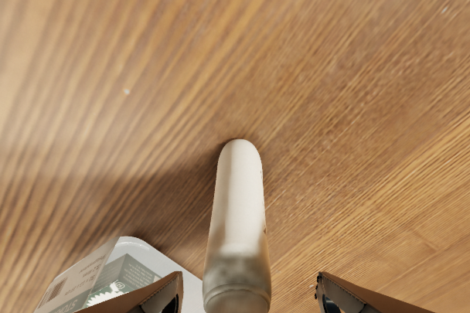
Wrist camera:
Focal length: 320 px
Measure the sideways offset of the spot at (78,91) from the jaws.
[a] 9.9 cm to the right [b] 9.9 cm to the left
b
gripper to the spot at (446,49): go left or go right?
[a] right [b] left
a
How far is the spot at (442,156) laterally from where the fingertips are?
[a] 12.8 cm to the left [b] 12.8 cm to the right
b
vertical gripper-frame offset to the spot at (446,49)?
[a] 11.7 cm up [b] 11.7 cm down
a
How much does the wrist need to advance for the fingertips to be even with the spot at (442,156)?
[a] 6.5 cm [b] 1.7 cm [c] 2.7 cm [d] 4.2 cm
a
How much higher or lower than the tool line is the spot at (78,91), as seen by the wrist camera?
[a] 9.5 cm up [b] 9.5 cm down
a
How far ahead, along the approach direction, is the spot at (446,49) from the gripper fingers?
[a] 2.7 cm [b] 3.9 cm
b
